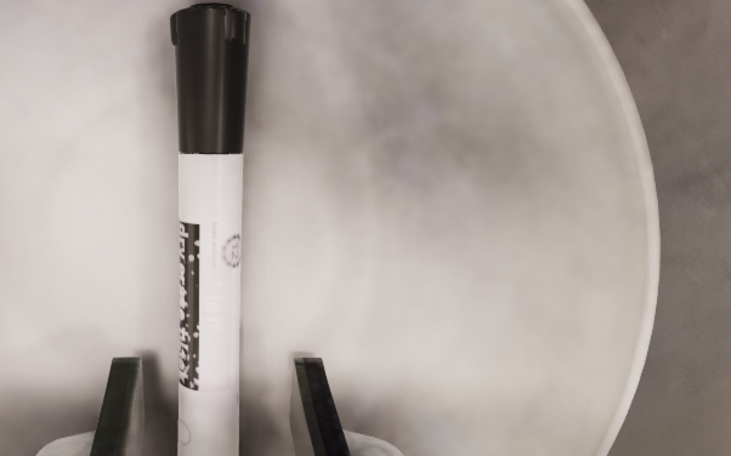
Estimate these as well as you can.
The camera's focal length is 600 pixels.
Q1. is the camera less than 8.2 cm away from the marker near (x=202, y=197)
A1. No.

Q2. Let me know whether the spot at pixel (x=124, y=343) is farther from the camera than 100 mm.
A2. Yes.

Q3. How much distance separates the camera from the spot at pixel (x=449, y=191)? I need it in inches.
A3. 6.3 in.

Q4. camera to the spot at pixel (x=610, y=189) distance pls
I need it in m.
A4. 0.126 m.

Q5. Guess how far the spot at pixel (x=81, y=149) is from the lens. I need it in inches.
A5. 5.8 in.

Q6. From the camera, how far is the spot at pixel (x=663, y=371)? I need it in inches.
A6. 8.5 in.

